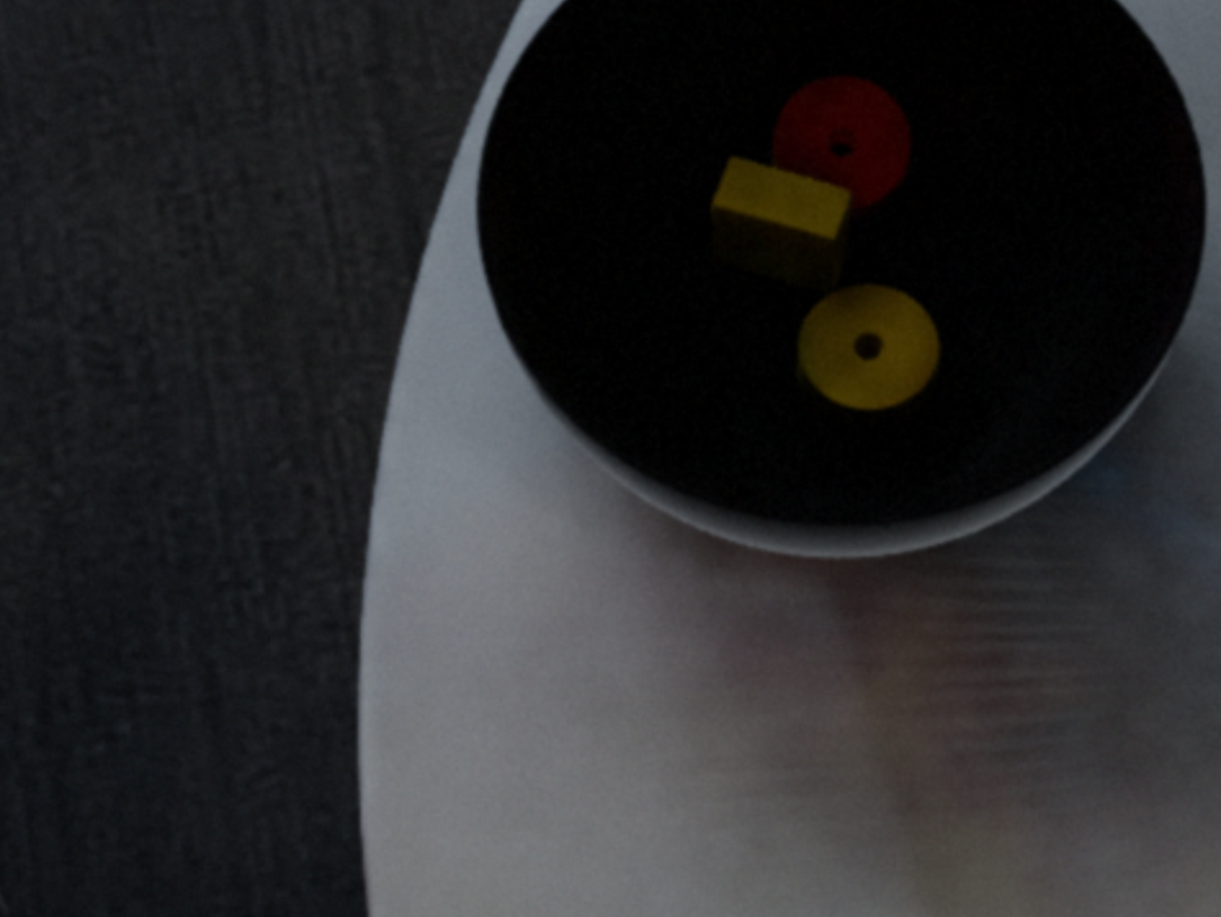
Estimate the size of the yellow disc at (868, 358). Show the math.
Actual size ≈ 3.7 cm
Edges: (868, 286), (868, 432)
Size in pixels = 432 − 286 = 146 px
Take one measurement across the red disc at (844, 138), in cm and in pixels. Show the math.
Actual size ≈ 3.6 cm
Edges: (788, 100), (904, 180)
Size in pixels = √((904 − 788)² + (180 − 100)²) = 141 px
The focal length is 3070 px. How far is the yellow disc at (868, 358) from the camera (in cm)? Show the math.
Distance = focal length × actual size / size in pixels = 3070 × 3.7 / 146 = 77.8 cm
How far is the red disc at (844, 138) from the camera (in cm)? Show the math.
Distance = focal length × actual size / size in pixels = 3070 × 3.6 / 141 = 78.4 cm
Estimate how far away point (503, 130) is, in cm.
73.5
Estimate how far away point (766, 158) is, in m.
0.797
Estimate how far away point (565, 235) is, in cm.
76.9
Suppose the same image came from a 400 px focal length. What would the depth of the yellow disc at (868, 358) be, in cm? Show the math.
Distance = focal length × actual size / size in pixels = 400 × 3.7 / 146 = 10.1 cm
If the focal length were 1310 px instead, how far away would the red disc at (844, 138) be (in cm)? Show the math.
Distance = focal length × actual size / size in pixels = 1310 × 3.6 / 141 = 33.4 cm
